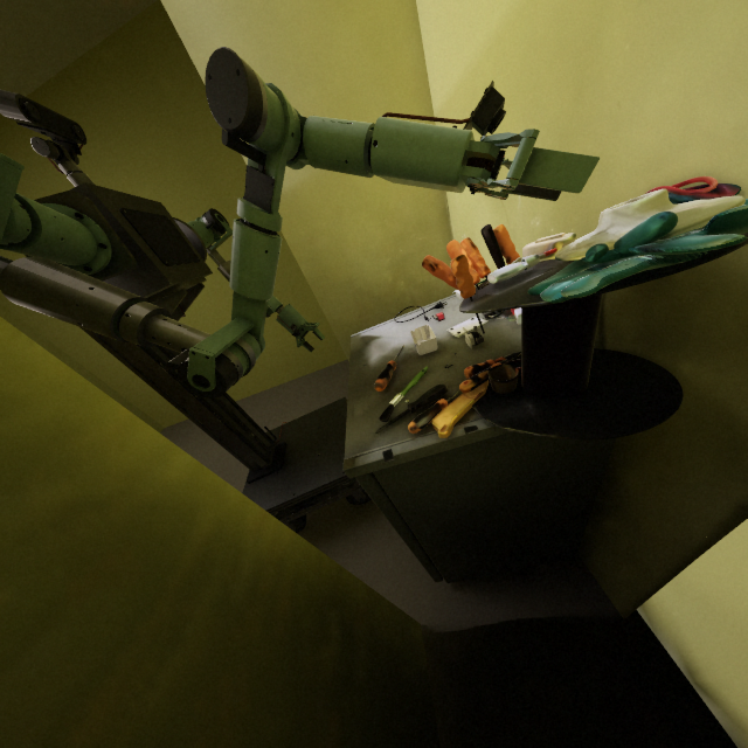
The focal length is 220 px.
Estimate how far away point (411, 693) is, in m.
0.548
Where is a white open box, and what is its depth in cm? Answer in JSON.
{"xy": [422, 334], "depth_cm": 64.6}
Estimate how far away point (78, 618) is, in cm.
14.6
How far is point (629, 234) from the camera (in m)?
0.174
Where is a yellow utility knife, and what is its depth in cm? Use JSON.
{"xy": [458, 408], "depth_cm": 39.7}
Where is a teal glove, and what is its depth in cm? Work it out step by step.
Location: (718, 229)
Endpoints: (661, 211), (668, 254)
Apparent size = √((668 − 661)² + (254 − 211)²) = 44 px
Real size ≈ 3.0 cm
Distance from the camera = focal length × real size / apparent size = 220 × 3.0 / 44 = 15.0 cm
